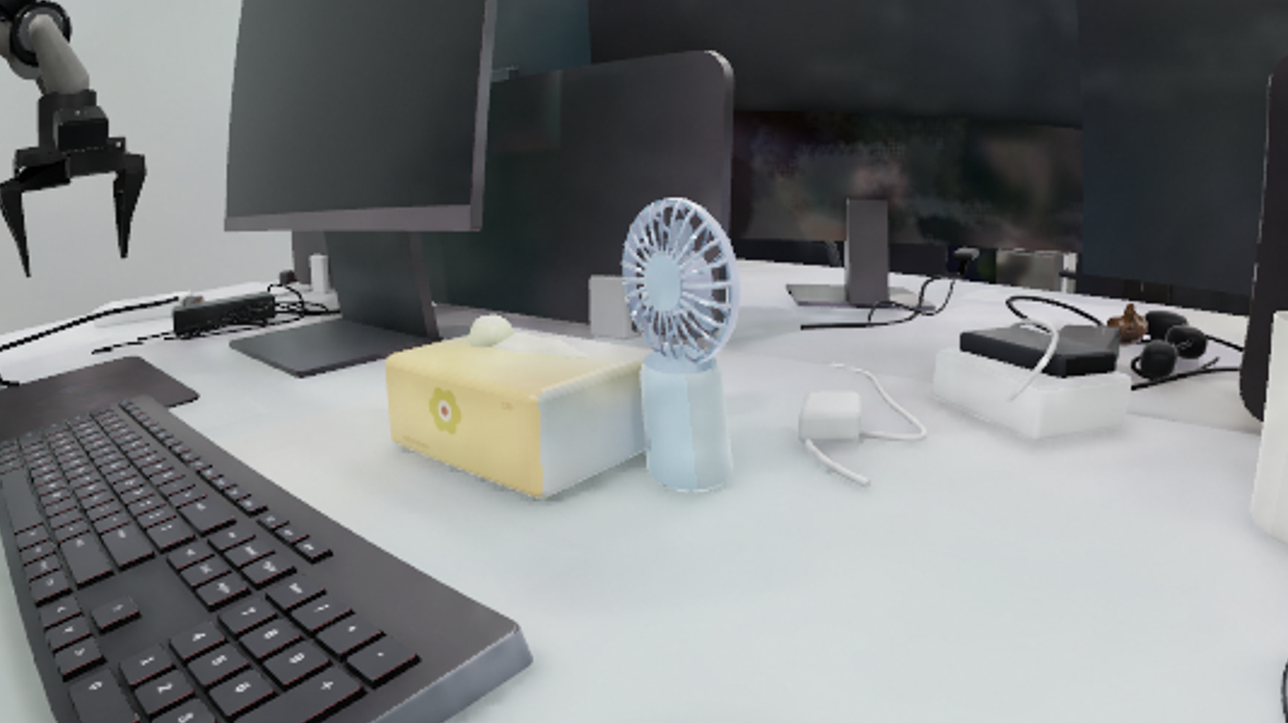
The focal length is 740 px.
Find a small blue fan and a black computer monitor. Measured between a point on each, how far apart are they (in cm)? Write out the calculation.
Small blue fan: at (666, 394), depth ~ 33.1 cm
Black computer monitor: at (319, 68), depth ~ 57.0 cm
Offset across the image ~ 45.6 cm
Depth offset = 57.0 - 33.1 = 23.9 cm
Straight-line distance = sqrt(offset across the image**2 + depth offset**2) = sqrt(45.6**2 + 23.9**2) = 51.5 cm
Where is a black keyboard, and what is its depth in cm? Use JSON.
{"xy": [189, 635], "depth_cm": 18.1}
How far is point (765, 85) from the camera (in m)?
0.782
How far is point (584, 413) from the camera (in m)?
0.344
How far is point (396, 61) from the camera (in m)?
0.492
